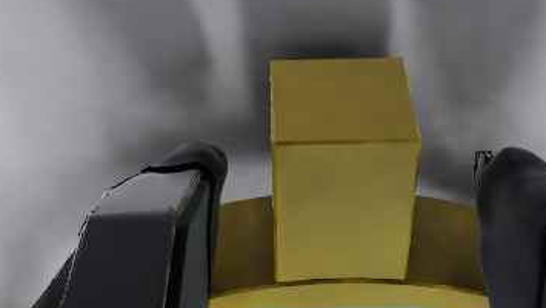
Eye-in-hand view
**Could you estimate how far the surface at 316,34 is from the camera, in millimetres?**
105

**Can you see whether the surface at 6,277 or the surface at 391,302 is farther from the camera?**
surface at 6,277

**Need depth of the surface at 351,273 from the camera. [millimetres]**
101

**Say the depth of the surface at 379,245. [millimetres]**
98

